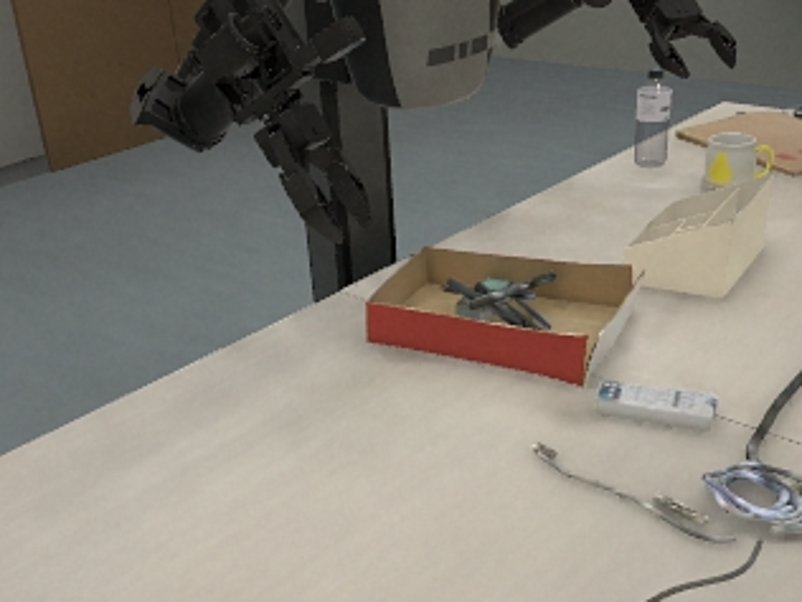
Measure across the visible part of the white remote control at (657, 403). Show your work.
Actual size ≈ 13.8 cm
Edges: (596, 394), (715, 413)
Apparent size = √((715 − 596)² + (413 − 394)²) = 121 px
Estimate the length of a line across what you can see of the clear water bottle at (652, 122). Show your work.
Actual size ≈ 17.3 cm
Edges: (650, 167), (655, 78)
Apparent size = √((655 − 650)² + (167 − 78)²) = 89 px
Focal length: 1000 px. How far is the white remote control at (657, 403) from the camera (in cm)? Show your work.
Distance from the camera = focal length × actual size ÷ apparent size = 1000 × 13.8 ÷ 121 = 114.0 cm
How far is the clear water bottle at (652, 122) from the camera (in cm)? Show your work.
Distance from the camera = focal length × actual size ÷ apparent size = 1000 × 17.3 ÷ 89 = 194.4 cm
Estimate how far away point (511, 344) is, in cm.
132.7
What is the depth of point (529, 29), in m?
1.848
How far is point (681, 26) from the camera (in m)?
1.764
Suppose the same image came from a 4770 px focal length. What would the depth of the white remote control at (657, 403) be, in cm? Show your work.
Distance from the camera = focal length × actual size ÷ apparent size = 4770 × 13.8 ÷ 121 = 544.0 cm
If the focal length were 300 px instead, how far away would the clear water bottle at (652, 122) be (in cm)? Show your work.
Distance from the camera = focal length × actual size ÷ apparent size = 300 × 17.3 ÷ 89 = 58.3 cm
